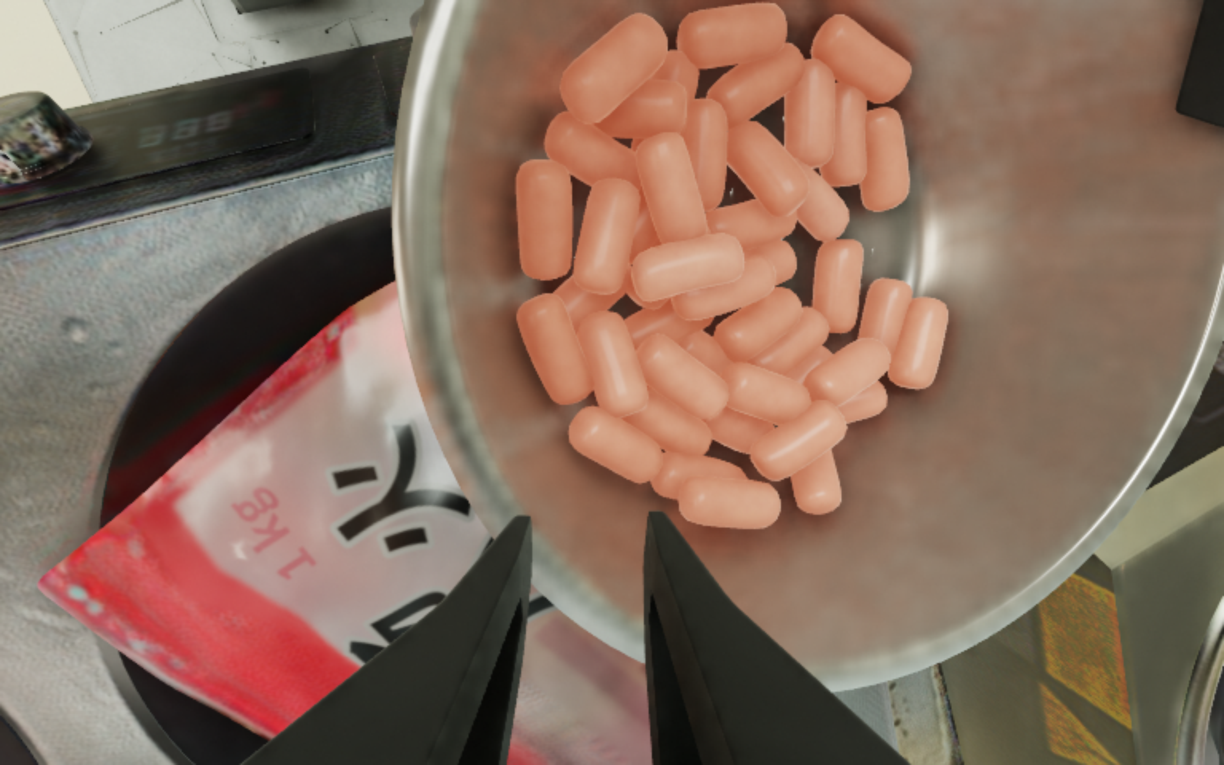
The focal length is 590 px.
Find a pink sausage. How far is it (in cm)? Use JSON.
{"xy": [883, 187], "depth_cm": 24.2}
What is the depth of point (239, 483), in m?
0.184
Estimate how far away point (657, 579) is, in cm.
9.2
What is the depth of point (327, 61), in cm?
27.9
